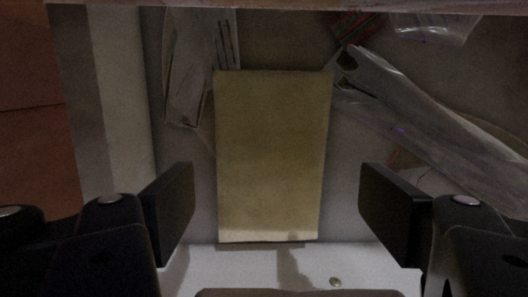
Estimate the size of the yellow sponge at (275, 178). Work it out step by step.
Physical span ≈ 11.3 cm
Endpoints: (273, 70), (277, 241)
Span in pixels = √((277 - 273)² + (241 - 70)²) = 171 px
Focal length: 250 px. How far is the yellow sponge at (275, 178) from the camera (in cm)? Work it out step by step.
Depth = focal length · physical span / span in pixels = 250 · 11.3 / 171 = 16.5 cm
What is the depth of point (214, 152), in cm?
17.9
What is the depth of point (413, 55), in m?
0.17
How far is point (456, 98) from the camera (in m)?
0.18
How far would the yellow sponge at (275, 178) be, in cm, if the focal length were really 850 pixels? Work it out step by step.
Depth = focal length · physical span / span in pixels = 850 · 11.3 / 171 = 56.2 cm
